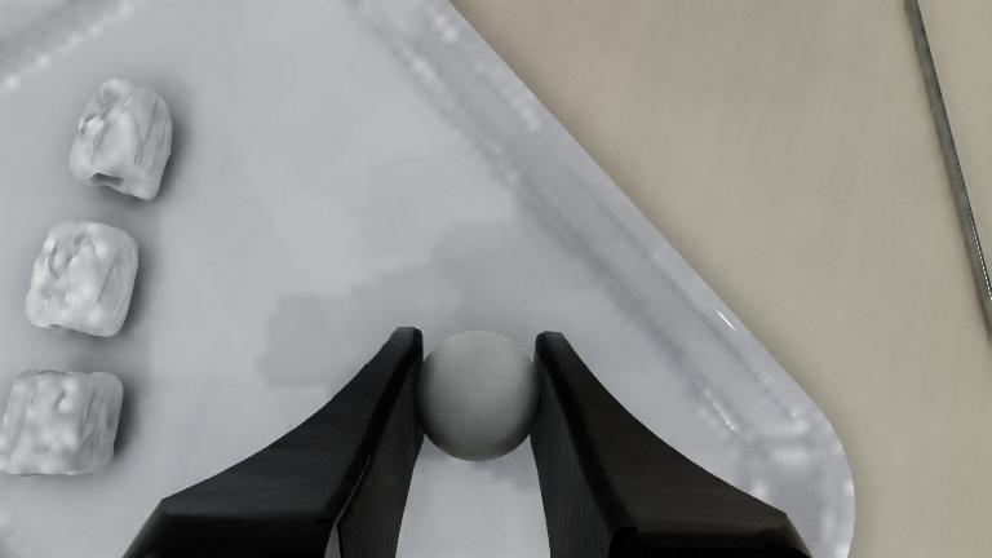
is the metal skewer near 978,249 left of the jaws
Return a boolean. false
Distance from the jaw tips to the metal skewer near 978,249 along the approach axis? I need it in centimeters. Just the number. 4.6
